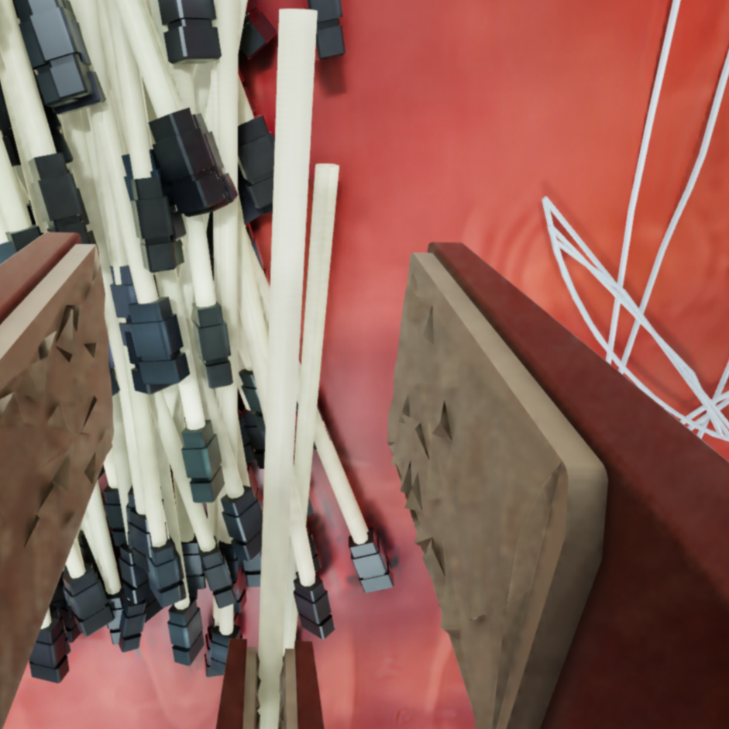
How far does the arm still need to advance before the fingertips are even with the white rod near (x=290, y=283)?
1.2 inches

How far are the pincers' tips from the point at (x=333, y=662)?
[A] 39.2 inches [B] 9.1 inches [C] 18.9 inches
[B]

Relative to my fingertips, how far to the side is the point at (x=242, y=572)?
Left by 0.3 inches

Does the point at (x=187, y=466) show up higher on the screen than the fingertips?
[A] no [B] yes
[A]

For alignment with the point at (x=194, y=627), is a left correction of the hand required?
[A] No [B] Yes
[B]

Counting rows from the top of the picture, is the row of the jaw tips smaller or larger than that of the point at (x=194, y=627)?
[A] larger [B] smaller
[B]

